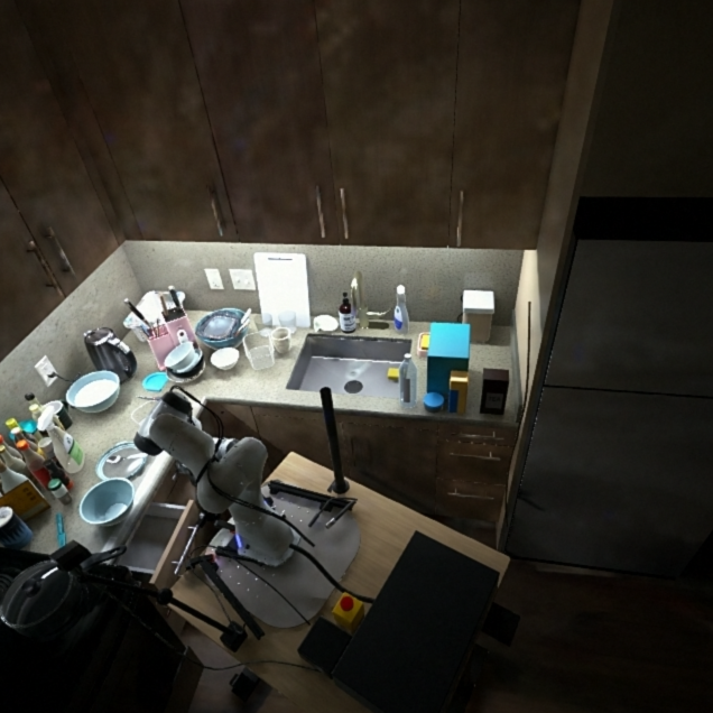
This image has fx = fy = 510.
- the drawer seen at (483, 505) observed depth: 2.42 m
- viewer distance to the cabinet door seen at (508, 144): 1.61 m
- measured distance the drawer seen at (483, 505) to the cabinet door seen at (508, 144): 1.60 m
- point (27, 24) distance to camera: 1.59 m
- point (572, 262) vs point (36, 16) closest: point (572, 262)
